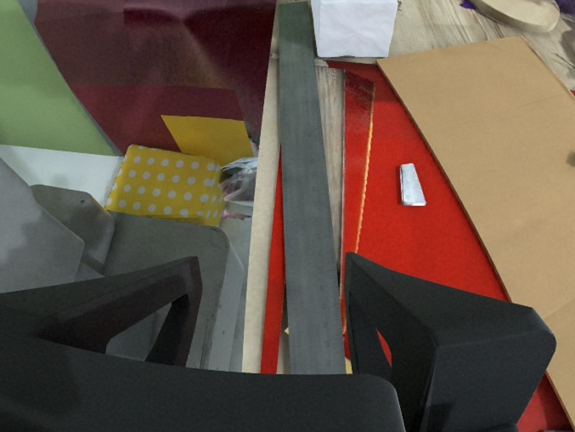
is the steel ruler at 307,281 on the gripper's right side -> Yes
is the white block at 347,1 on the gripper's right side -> Yes
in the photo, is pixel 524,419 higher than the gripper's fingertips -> No.
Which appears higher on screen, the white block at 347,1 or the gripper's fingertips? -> The white block at 347,1 is higher in the picture.
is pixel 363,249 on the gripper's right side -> Yes
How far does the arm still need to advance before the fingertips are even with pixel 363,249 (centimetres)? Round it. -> Pixel 363,249 lies ahead of the gripper tips, along the gripper axis, by 8 cm.
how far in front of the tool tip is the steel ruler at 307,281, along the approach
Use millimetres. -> The gripper's remaining advance to be level with the steel ruler at 307,281 is 62 mm.
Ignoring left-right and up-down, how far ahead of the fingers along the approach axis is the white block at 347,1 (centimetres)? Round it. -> The forward offset of the white block at 347,1 from the gripper's fingertips along the approach axis is 16 cm.
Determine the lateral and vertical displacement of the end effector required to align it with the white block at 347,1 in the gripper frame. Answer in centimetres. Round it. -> In the tool frame, pointing the fingers straight at the white block at 347,1 calls for a shift of 4 cm right and 11 cm up.
